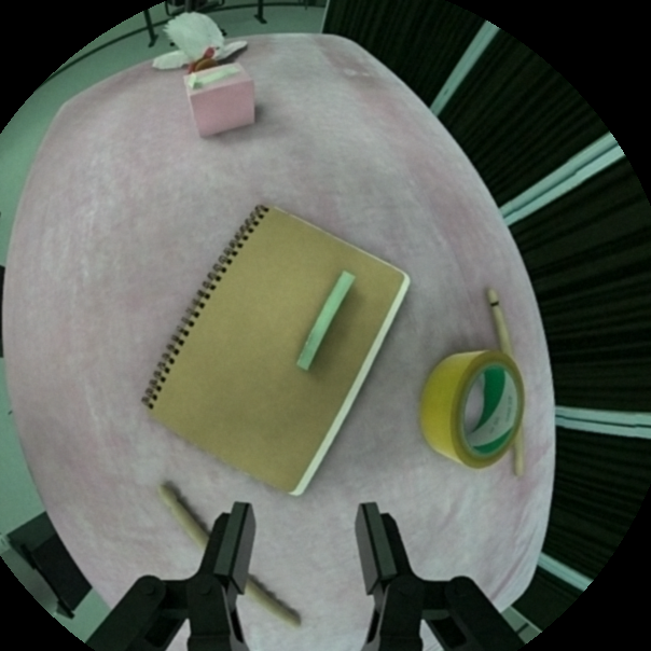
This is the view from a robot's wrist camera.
Operator: Forward distance along the tool axis, fingertips to the pink cube?
Robot: 17.0 centimetres
Operator: the pale green bar relative to the jaws, all three axes please
Robot: 1.1 centimetres right, 6.0 centimetres up, 10.7 centimetres forward
Operator: What's the fingertip-to-target distance if the target is the yellow tape roll located at 440,387?
Robot: 15.8 centimetres
Operator: image from the wrist: is it up or down to get on the pink cube
Robot: up
Operator: Up or down relative to the camera picture to get the arm pointing at the surface at 376,262?
Robot: up
Operator: does the brown spiral notebook located at 259,423 fall within 20 centimetres of gripper tips
Robot: yes
Operator: Compute the depth of the wooden drumstick located at 170,499 in camera coordinates.
Robot: 17.0 centimetres
Operator: To grab the wooden drumstick located at 170,499, do I steer left or right?
Robot: left
